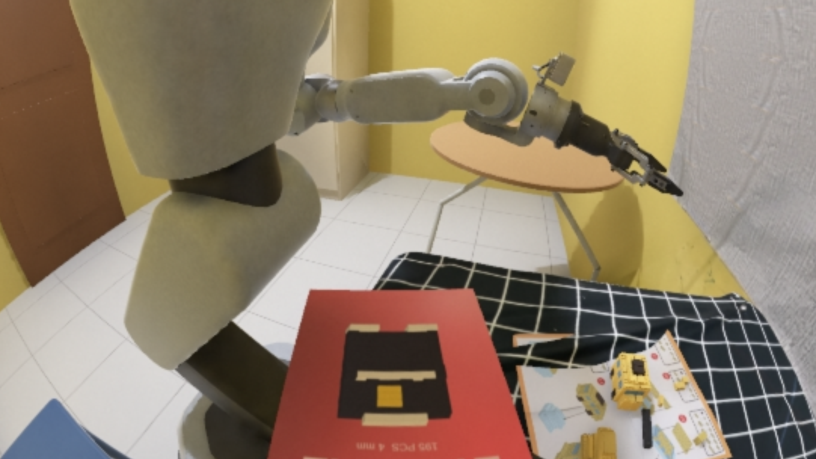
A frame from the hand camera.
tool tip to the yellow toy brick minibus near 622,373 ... 23.1 cm
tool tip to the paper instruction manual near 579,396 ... 21.5 cm
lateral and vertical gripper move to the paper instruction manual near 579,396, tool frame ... 15.3 cm to the right / 5.8 cm down
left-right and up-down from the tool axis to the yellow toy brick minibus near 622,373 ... 18.8 cm to the right / 3.9 cm down
